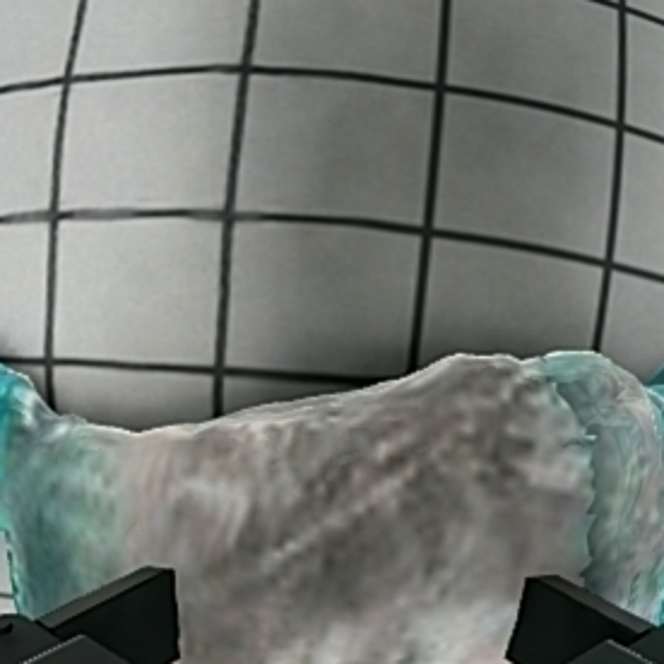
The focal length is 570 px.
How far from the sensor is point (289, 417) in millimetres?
122

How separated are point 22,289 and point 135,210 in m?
0.038

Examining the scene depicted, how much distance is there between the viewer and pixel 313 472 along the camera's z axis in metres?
0.107

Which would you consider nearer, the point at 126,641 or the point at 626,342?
the point at 126,641

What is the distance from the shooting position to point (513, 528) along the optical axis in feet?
0.339

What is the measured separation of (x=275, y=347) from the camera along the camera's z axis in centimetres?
14.1

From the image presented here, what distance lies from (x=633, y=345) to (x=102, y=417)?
0.466 feet

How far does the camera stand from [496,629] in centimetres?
10.6

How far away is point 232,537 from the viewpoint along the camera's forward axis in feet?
0.345

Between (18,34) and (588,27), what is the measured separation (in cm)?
15.2

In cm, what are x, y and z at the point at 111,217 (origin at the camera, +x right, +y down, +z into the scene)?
(-5.5, -3.1, 13.9)

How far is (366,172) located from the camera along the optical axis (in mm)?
137

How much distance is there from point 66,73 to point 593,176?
0.452 ft

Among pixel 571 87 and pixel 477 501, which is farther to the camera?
pixel 571 87

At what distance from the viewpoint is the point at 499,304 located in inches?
5.49

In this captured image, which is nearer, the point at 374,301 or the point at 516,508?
the point at 516,508

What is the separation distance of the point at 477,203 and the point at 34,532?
0.135 m

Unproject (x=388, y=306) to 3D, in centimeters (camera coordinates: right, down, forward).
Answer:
(1.4, -0.6, 14.0)

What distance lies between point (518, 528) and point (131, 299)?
0.347 ft

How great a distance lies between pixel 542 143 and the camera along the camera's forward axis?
0.446 feet

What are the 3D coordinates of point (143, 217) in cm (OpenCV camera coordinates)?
(-4.6, -3.0, 13.9)
